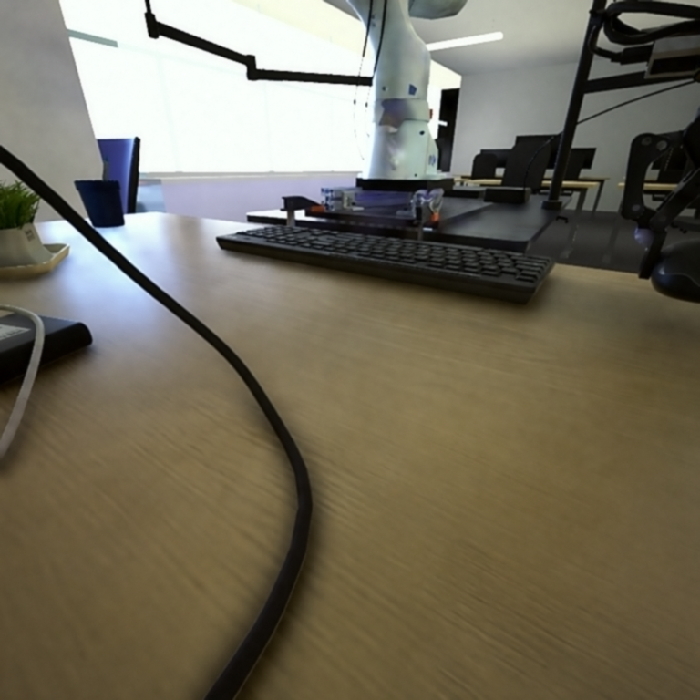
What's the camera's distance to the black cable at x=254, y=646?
0.090 m.
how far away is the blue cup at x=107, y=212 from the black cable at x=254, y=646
0.834 m.
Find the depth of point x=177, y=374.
0.222 m.
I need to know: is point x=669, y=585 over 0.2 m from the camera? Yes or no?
No.
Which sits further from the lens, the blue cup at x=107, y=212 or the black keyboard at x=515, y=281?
The blue cup.
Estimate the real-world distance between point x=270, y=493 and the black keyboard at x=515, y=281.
0.296 m.
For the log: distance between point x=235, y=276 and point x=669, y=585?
0.412 m.
